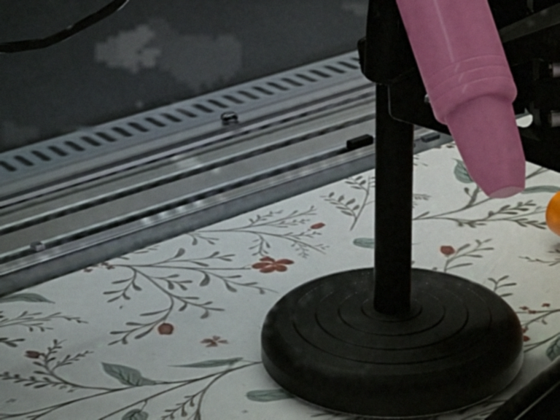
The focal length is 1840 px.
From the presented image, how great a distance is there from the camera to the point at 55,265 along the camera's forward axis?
2.983ft

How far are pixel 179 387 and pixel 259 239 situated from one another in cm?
15.0

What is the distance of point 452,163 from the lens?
1004 mm

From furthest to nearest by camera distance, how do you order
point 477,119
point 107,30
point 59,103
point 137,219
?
point 107,30 > point 59,103 > point 137,219 > point 477,119

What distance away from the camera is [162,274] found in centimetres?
88.8

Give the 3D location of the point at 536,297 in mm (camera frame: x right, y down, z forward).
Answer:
(119, 40, 857)

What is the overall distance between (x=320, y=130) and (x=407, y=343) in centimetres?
30.1

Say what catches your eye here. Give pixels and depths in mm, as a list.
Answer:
- black microphone stand [380, 336]: 780 mm
- bright pink microphone [454, 44]: 679 mm

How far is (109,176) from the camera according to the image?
1015 millimetres

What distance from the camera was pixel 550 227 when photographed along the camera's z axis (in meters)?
0.90

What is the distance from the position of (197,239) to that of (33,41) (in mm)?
241

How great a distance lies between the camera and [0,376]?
80.0cm

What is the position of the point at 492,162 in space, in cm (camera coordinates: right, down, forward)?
(7.7, -1.7, 67.1)

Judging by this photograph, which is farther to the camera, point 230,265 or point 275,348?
point 230,265

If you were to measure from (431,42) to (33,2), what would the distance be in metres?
0.64

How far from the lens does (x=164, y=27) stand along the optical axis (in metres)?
1.22

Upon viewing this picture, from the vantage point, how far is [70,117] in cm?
107.1

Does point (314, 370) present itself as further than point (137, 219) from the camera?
No
